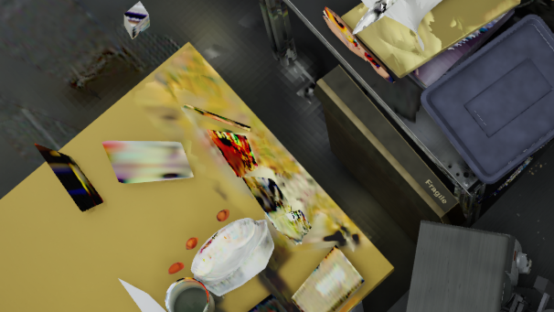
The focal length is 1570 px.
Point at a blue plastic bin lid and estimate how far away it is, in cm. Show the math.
Location: (506, 120)
Edges: (475, 52), (545, 143)
Size in pixels = sqrt((545 - 475)**2 + (143 - 52)**2) = 115 px
Physical size ~ 25.6 cm
Depth = focal length * physical size / size in pixels = 1570 * 25.6 / 115 = 349.5 cm
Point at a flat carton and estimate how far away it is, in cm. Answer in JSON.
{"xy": [367, 141], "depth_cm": 373.5}
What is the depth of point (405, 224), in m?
4.206
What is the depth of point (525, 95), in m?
3.547
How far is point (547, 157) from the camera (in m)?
3.608
